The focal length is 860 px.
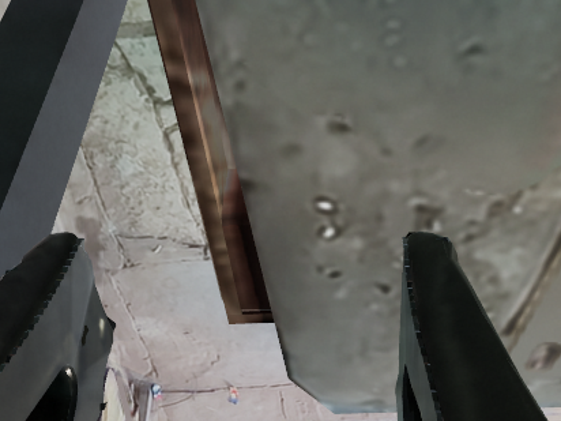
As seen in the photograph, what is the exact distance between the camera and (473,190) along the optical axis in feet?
0.60

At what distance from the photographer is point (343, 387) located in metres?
0.24

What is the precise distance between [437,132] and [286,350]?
0.273 feet

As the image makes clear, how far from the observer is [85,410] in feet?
0.32

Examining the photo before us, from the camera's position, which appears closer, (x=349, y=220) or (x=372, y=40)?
(x=372, y=40)

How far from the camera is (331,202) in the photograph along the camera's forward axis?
187mm

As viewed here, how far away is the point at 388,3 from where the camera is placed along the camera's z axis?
0.491ft

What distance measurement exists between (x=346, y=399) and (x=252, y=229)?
0.07 metres

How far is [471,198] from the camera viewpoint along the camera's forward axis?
0.18 m

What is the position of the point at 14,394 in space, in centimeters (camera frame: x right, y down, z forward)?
(-2.4, 1.6, 7.9)

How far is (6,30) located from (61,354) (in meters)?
0.42

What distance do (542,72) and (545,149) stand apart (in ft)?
0.07

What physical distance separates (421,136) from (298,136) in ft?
0.08

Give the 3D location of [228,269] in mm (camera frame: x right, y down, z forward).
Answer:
(-13, 14, 213)

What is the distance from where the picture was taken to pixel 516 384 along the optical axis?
70 mm

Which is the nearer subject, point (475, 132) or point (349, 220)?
point (475, 132)

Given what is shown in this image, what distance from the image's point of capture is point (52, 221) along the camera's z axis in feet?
1.40

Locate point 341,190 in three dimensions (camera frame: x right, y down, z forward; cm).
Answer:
(1.3, -0.4, 18.4)

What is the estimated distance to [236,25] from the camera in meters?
0.15
